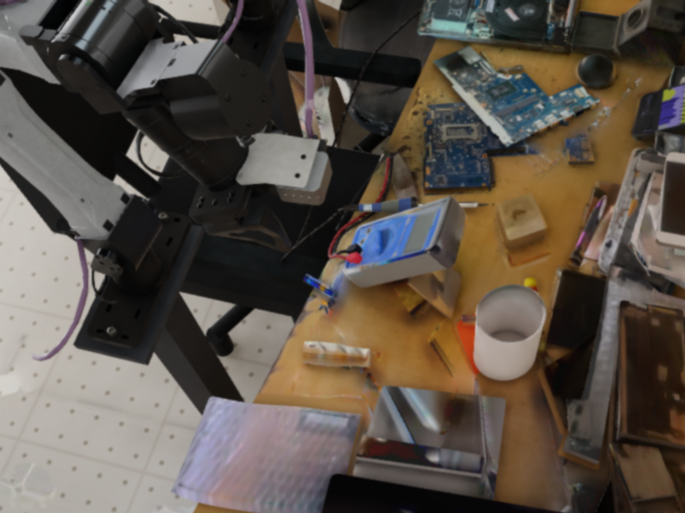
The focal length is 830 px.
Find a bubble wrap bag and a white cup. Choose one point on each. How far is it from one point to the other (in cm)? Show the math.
Bubble wrap bag: at (303, 440), depth ≈ 101.2 cm
White cup: at (506, 321), depth ≈ 104.5 cm
Offset in the image plane ≈ 29.1 cm
Depth offset = 104.5 - 101.2 = 3.3 cm
Total distance = √(offset in the image plane² + depth offset²) = √(29.1² + 3.3²) = 29.3 cm
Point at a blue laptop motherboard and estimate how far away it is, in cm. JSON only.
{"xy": [519, 106], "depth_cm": 121.0}
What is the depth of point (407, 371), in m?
1.056
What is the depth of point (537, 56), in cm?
126.6
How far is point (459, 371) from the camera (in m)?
1.051
